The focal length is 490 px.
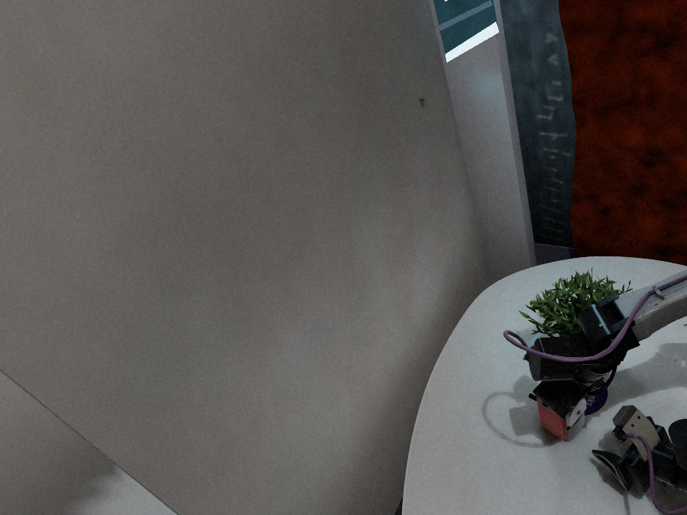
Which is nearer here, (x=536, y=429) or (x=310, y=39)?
(x=310, y=39)

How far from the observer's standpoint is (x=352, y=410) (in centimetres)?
108.6

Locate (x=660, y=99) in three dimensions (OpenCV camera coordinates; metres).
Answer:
(0.686, -0.342, 1.012)

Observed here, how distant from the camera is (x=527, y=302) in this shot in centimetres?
129.4

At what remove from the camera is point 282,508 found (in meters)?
0.936

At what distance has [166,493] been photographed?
0.732 metres

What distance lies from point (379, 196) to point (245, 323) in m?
0.429

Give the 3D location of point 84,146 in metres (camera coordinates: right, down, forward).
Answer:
(-0.293, -0.127, 0.590)

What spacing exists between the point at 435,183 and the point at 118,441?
91.7 centimetres

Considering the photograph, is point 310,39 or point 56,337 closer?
point 56,337

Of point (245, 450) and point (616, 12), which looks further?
point (616, 12)

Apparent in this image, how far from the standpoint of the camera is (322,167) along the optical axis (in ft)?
3.013

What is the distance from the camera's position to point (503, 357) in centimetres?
119.1

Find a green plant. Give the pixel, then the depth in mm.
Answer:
(550, 313), 978 mm

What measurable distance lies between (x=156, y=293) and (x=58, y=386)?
0.500 feet

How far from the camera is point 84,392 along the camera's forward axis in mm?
623

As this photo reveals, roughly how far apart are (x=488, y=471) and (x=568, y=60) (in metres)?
0.906

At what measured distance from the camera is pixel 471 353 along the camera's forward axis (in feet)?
4.049
